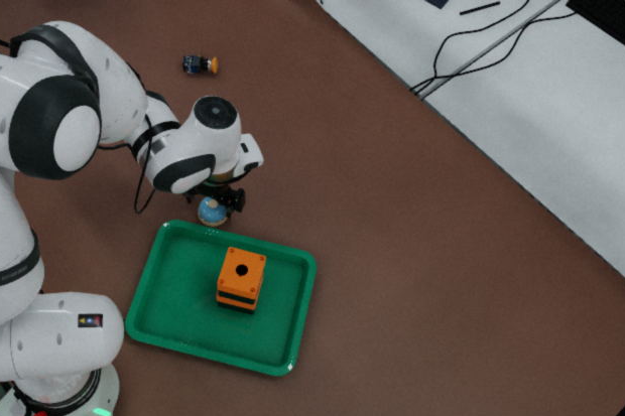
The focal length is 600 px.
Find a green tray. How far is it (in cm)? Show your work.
Position in the image: (174, 305)
Opposite edges: (141, 276), (305, 317)
Span in the image = sqrt((305 - 141)**2 + (317 - 276)**2) = 169 px
Actual span ~ 33.5 cm
Depth = focal length * actual span / span in the image = 600 * 33.5 / 169 = 118.9 cm
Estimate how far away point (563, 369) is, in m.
1.194
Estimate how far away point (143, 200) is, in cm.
130.1
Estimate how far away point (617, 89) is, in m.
1.542
